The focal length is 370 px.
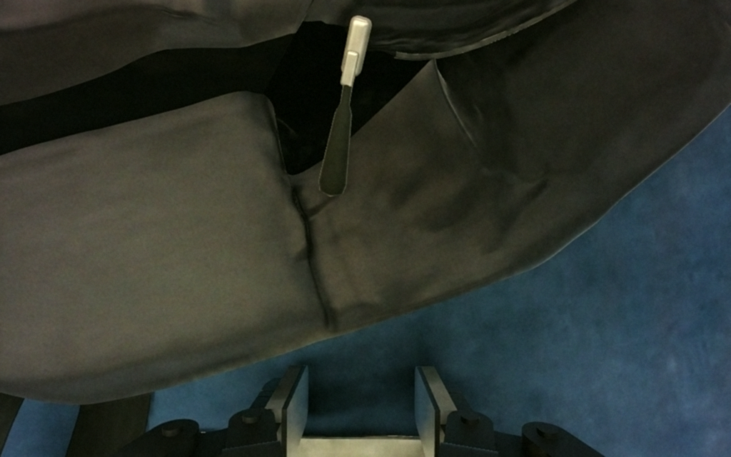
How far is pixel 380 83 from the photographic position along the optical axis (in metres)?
0.14

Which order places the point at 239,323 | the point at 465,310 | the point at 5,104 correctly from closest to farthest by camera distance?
1. the point at 5,104
2. the point at 239,323
3. the point at 465,310

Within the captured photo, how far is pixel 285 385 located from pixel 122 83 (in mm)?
97

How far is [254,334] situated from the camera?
94 millimetres

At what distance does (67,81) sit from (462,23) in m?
0.09

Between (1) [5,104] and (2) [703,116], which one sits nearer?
(1) [5,104]

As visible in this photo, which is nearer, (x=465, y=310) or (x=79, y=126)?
(x=79, y=126)

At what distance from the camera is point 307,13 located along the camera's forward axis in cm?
7.8

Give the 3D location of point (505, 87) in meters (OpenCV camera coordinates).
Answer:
(0.042, -0.042, 0.111)

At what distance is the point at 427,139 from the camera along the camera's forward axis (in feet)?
0.31

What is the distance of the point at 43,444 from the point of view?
14.6cm

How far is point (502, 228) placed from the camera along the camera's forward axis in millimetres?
100

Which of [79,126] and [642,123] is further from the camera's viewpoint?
[642,123]

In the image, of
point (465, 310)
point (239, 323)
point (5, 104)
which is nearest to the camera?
point (5, 104)

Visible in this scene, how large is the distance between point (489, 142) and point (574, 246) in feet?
0.24

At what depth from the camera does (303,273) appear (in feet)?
0.32

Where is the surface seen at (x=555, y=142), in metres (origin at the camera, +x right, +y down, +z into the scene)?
(0.053, -0.024, 0.104)

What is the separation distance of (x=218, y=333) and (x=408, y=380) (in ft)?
0.27

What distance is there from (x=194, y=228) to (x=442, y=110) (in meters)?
0.07

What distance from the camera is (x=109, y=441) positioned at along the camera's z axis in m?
0.14

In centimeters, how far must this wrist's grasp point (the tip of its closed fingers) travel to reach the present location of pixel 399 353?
2.1

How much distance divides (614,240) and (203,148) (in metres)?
0.15

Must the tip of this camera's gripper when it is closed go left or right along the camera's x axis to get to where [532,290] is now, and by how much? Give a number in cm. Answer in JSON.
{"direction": "right", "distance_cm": 6.7}

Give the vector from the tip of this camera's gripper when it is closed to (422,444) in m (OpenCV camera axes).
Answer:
(0.021, 0.010, -0.014)

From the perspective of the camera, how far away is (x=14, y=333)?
0.09 meters

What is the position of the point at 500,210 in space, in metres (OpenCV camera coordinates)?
(0.036, -0.005, 0.099)
